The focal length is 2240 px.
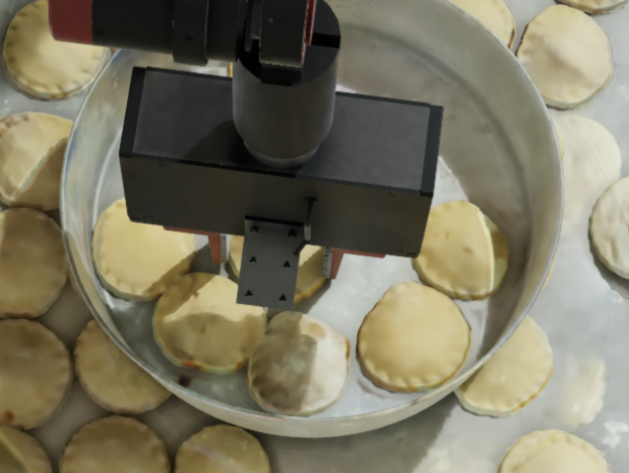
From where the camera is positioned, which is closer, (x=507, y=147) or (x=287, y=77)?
(x=287, y=77)

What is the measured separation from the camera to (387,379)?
113.1 centimetres

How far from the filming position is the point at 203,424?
45.09 inches

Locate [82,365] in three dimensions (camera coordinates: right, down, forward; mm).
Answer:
(-119, 66, 1149)

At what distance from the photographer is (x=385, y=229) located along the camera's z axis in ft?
3.382

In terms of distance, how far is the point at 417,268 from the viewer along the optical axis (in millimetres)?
1156

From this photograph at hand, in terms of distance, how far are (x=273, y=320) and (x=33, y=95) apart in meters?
0.185

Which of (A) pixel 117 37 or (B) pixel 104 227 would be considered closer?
(A) pixel 117 37

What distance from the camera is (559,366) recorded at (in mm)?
1156

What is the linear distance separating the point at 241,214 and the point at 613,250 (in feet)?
0.760

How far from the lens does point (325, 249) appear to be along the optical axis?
111.0cm

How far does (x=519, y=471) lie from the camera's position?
1.131m

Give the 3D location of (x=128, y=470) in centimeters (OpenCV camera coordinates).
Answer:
(-9.4, 11.8, 112.6)

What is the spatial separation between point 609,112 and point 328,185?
26.7 cm

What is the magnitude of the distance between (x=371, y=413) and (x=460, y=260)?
0.379ft

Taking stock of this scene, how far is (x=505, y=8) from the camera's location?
3.984ft

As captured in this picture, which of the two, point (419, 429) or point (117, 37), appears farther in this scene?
point (419, 429)

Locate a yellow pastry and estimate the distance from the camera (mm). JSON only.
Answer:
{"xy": [453, 238], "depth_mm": 1151}
